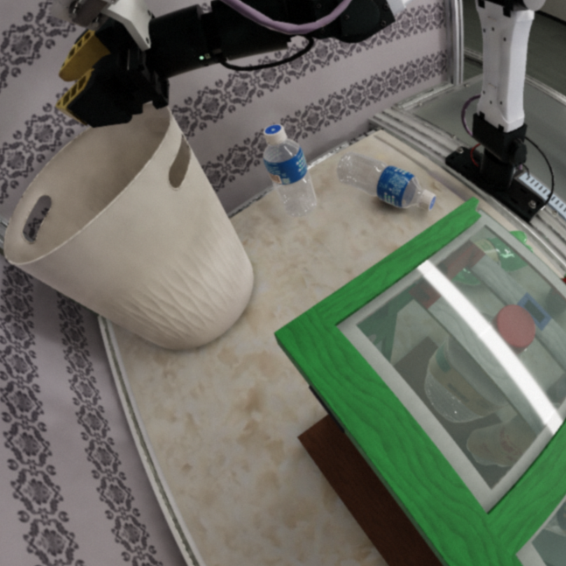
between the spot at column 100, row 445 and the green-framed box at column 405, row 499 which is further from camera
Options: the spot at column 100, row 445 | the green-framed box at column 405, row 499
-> the spot at column 100, row 445
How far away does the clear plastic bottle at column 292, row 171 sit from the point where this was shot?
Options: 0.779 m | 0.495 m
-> 0.495 m
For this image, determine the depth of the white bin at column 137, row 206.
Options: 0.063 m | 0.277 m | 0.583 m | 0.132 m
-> 0.277 m
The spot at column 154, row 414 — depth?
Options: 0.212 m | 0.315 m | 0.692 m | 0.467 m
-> 0.467 m
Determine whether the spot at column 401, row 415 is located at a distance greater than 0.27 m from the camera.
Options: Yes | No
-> No
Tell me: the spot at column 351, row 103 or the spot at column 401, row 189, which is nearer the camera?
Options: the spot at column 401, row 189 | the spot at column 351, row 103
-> the spot at column 401, row 189
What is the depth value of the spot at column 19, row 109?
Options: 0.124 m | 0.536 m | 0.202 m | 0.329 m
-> 0.329 m
